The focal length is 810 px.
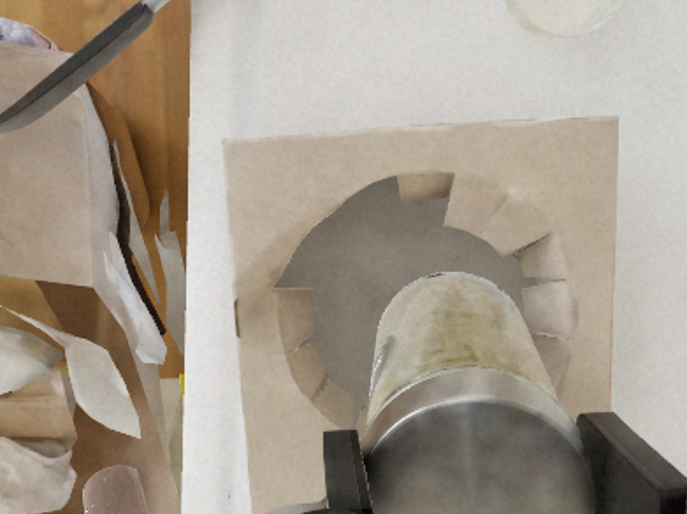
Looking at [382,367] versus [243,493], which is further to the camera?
[243,493]

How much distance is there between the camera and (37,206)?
44.3 cm

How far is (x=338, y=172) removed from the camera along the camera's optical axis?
0.718ft

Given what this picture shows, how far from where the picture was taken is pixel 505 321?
19.3cm

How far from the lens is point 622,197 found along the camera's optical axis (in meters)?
0.306

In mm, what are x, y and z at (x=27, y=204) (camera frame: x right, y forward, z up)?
(-171, 437, 28)

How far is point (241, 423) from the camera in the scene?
0.310 m

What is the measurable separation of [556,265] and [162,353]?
0.248m

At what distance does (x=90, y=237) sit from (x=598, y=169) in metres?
0.305

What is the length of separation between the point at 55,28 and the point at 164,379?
0.548 meters

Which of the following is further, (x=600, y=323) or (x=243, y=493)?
(x=243, y=493)

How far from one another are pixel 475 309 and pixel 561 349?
0.052 metres

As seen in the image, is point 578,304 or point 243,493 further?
point 243,493

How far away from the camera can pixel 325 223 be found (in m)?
0.298

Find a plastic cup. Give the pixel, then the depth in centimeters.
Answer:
[106, 507], 51.1 centimeters

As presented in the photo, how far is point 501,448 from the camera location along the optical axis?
0.144 m

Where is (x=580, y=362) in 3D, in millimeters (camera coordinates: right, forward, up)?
(68, 233, -30)

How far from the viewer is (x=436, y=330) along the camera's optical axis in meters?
0.182
